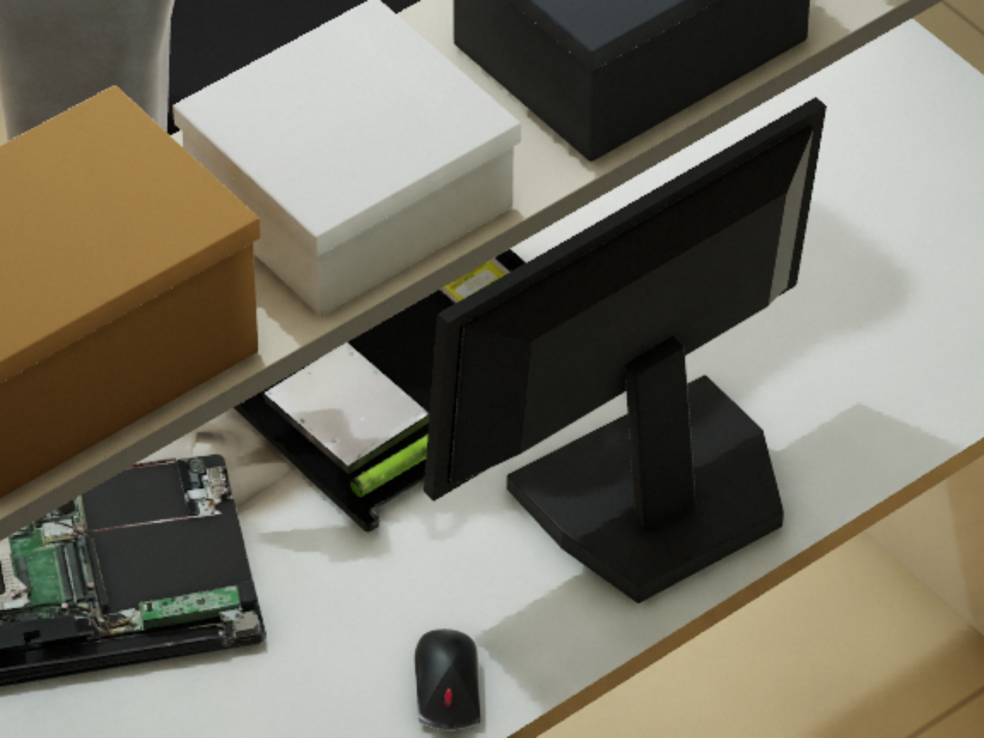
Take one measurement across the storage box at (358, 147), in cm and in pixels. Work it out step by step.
Physical size: about 21.1 cm
Edge pixels: (297, 39), (421, 258)
Size in pixels = sqrt((421 - 297)^2 + (258 - 39)^2) = 252 px
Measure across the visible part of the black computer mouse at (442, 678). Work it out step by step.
Physical size: about 5.8 cm
Edge pixels: (415, 680), (478, 677)
Size in pixels = sqrt((478 - 415)^2 + (680 - 677)^2) = 63 px
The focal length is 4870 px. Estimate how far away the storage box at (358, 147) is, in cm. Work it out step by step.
Depth = focal length * physical size / size in pixels = 4870 * 21.1 / 252 = 407.8 cm
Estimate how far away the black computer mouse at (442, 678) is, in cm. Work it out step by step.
Depth = focal length * physical size / size in pixels = 4870 * 5.8 / 63 = 448.3 cm
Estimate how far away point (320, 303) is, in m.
3.884
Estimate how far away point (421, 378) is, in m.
4.753
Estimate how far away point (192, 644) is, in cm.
450.3
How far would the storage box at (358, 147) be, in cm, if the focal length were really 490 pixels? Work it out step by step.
Depth = focal length * physical size / size in pixels = 490 * 21.1 / 252 = 41.0 cm
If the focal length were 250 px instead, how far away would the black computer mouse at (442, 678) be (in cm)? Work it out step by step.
Depth = focal length * physical size / size in pixels = 250 * 5.8 / 63 = 23.0 cm
